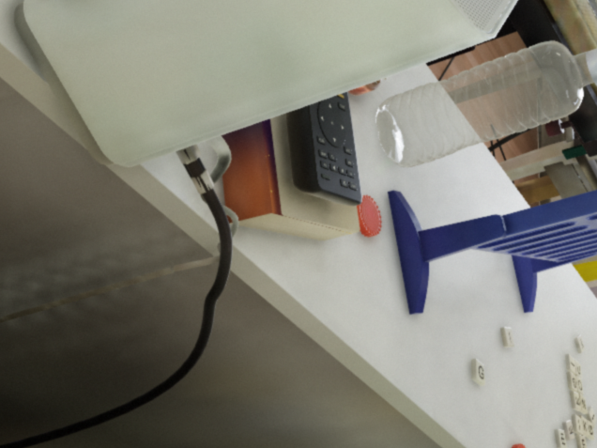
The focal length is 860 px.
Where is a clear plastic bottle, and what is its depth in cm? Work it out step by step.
Pixel: (506, 105)
Edges: (379, 139), (588, 67)
Size in the image = √((588 - 379)² + (139 - 67)²) = 221 px
True size ≈ 18.1 cm
Distance = focal length × true size / size in the image = 860 × 18.1 / 221 = 70.4 cm
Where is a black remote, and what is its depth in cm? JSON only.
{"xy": [318, 163], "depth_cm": 53.0}
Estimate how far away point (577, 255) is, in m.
0.887
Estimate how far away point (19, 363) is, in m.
0.674
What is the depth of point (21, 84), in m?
0.431
